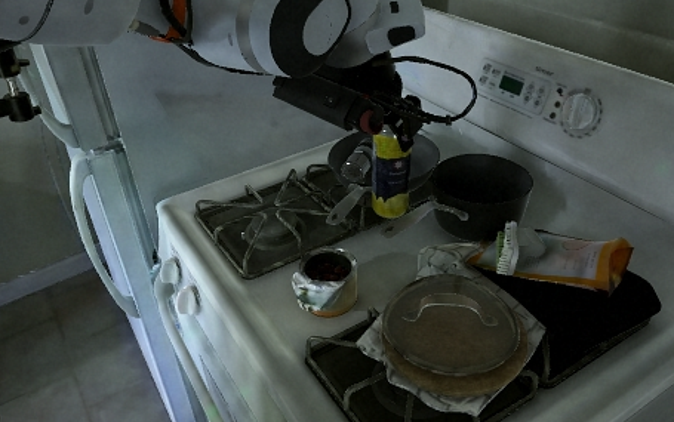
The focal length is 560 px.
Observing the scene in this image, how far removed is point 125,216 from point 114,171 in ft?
0.338

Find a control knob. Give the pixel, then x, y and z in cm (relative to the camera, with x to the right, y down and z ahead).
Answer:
(578, 111), at (34.9, -14.3, 82.3)

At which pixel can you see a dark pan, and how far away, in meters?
(491, 193), 1.025 meters

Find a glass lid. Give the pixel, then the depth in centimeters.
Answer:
(425, 314), 69.5 centimeters

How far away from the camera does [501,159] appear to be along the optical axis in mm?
987

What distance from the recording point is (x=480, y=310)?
2.279 ft

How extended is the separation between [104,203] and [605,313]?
86.8 centimetres

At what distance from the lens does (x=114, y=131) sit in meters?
1.011

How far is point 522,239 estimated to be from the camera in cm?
79.4

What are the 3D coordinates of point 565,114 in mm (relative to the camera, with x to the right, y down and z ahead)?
(339, -143, 846)

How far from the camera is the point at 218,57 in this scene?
595 mm

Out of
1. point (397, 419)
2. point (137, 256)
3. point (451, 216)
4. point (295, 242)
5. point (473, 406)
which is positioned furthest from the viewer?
point (137, 256)

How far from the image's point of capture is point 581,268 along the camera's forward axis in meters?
0.741

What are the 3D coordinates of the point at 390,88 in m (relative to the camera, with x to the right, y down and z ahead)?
(0.066, -0.153, 0.703)

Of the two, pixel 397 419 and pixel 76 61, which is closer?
pixel 397 419

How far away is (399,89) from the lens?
0.690m

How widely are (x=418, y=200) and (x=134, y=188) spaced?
55.1 centimetres

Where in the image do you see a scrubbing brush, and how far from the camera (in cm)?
(505, 261), 77.3 cm

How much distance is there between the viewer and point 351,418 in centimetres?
66.3

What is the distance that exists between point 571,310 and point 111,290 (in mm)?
899

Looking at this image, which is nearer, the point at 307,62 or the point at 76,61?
the point at 307,62
